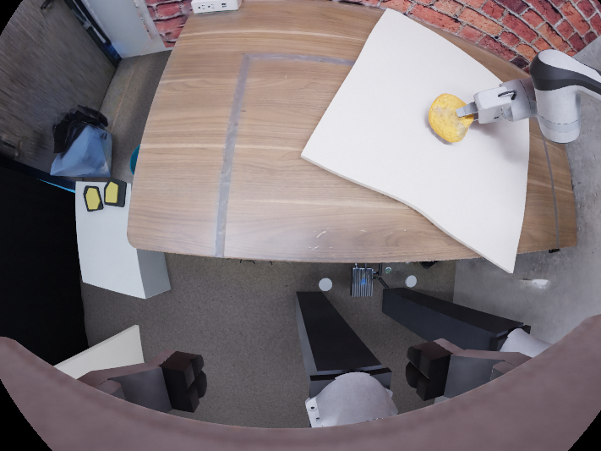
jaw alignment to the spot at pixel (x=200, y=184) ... 7 in to the left, 6 in up
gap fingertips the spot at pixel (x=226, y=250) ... 15 in
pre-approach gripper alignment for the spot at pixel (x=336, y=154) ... 3 in to the right, 9 in up
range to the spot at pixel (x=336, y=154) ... 18 in
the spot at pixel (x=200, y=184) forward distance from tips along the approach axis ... 14 in
